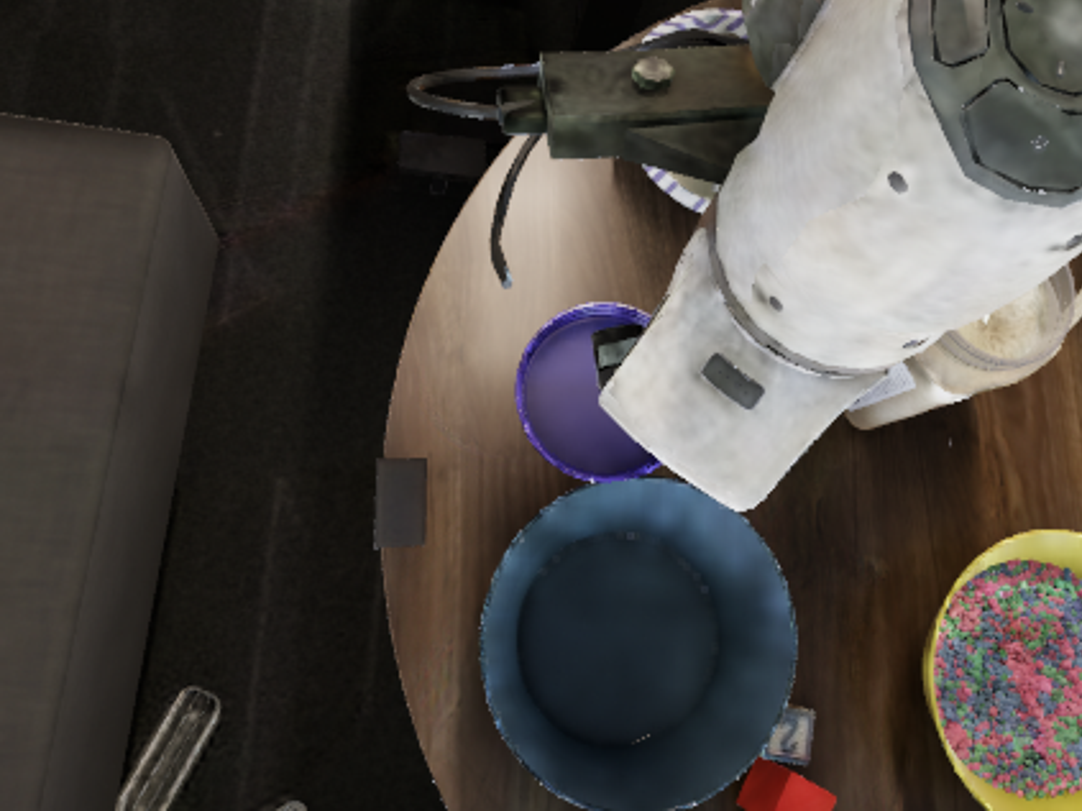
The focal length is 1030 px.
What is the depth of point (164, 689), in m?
1.487
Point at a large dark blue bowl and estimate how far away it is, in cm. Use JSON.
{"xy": [620, 594], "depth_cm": 61.8}
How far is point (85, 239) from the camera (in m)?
1.204
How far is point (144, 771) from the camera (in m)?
1.456
